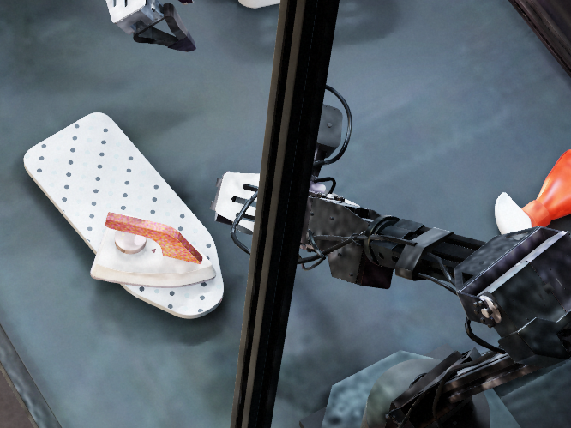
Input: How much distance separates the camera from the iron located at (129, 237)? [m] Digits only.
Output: 1.99
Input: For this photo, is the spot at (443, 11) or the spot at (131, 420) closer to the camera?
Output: spot at (131, 420)
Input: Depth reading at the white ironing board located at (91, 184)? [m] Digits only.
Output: 2.06
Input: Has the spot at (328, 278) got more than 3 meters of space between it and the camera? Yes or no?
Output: No.
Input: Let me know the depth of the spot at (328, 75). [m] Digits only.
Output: 2.19
